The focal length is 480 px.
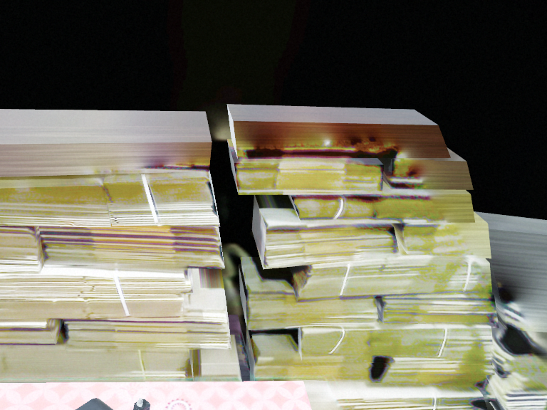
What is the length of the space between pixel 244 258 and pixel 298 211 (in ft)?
1.241

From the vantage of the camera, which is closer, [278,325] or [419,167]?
[419,167]

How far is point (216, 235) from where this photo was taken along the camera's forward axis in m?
1.354

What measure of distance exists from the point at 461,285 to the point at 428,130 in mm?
632

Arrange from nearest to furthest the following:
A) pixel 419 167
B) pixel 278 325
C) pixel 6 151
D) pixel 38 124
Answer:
pixel 6 151 < pixel 38 124 < pixel 419 167 < pixel 278 325

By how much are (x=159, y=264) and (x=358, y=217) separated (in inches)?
25.13

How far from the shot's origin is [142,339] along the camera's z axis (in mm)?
1444

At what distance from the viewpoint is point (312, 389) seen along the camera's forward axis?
1.755m

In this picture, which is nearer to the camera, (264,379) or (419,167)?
(419,167)

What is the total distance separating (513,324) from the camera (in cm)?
201.3

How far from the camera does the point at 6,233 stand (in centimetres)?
120.7

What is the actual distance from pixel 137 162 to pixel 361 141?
0.662 meters

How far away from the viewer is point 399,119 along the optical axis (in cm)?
149.1

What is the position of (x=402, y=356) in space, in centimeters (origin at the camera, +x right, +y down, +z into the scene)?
(49.8, 58.9, 184.5)

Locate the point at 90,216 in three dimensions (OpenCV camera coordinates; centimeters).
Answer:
(-47.2, 3.0, 123.0)

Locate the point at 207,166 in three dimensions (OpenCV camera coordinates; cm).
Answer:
(-17.7, -10.2, 127.8)

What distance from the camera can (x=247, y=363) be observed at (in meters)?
1.874

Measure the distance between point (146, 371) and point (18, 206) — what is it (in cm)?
65.9

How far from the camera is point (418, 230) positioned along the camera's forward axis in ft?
5.356

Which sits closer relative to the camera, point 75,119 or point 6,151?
point 6,151

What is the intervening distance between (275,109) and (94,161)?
1.877 feet

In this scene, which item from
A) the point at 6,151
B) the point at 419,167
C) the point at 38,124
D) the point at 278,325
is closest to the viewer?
the point at 6,151

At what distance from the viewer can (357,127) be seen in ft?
4.680
